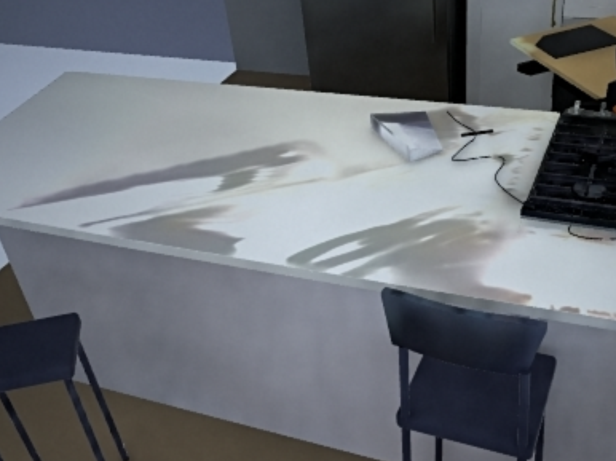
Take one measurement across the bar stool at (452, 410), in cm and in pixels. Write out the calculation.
Actual size ≈ 34.0 cm
Endpoints: (397, 410), (545, 410)
Size in pixels = 545 − 397 = 148 px
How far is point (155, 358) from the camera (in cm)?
265.0
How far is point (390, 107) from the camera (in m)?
2.53
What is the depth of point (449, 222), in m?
1.97
